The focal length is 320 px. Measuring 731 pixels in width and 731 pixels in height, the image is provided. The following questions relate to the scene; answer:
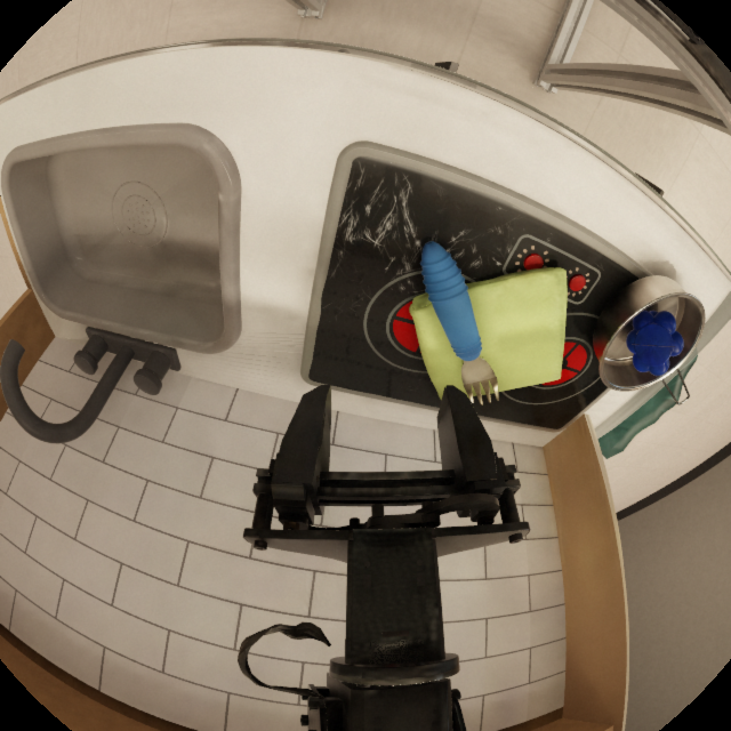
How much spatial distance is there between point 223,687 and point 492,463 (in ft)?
0.77

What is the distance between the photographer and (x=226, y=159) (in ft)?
0.43

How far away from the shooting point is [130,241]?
228mm

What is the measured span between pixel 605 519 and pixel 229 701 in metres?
0.34

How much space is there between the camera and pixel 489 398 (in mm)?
239

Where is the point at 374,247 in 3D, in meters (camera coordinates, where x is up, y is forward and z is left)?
(0.065, 0.170, -0.005)

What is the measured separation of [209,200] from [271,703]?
36.9 cm

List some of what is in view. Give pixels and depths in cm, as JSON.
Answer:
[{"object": "green cloth", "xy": [521, 306], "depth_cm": 17.8}, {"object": "blue bumpy ball", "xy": [647, 350], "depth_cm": 16.4}]

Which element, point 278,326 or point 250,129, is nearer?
point 250,129

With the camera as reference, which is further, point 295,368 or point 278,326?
point 295,368

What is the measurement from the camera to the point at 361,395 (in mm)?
273

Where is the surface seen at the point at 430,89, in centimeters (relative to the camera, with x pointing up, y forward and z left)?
(12.5, 10.7, -2.9)

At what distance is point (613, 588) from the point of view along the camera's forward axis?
0.17 metres

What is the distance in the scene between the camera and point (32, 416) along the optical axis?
5.61 inches

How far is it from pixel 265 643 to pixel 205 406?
206 millimetres

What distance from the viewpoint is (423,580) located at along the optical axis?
0.08 m

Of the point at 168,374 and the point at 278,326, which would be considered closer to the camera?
the point at 278,326

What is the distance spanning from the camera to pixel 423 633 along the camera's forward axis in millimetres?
66
